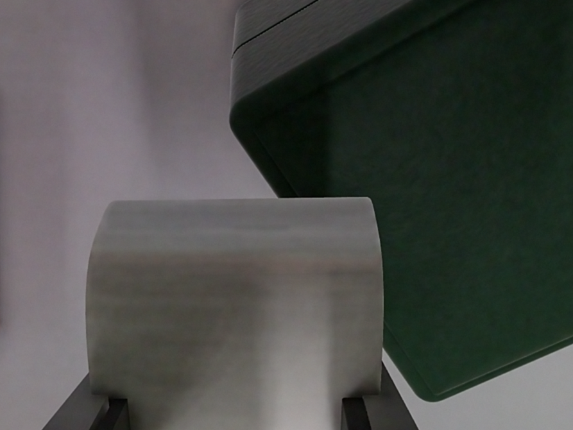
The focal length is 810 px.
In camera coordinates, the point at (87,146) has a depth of 0.269 m.
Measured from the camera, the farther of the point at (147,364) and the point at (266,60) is the point at (266,60).
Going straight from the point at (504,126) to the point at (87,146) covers 0.145 m.
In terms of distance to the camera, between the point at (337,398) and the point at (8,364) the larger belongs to the point at (8,364).
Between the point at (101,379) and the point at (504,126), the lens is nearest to the point at (101,379).
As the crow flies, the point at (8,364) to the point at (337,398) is 0.233 m.
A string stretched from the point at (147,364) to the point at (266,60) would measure 0.097 m.
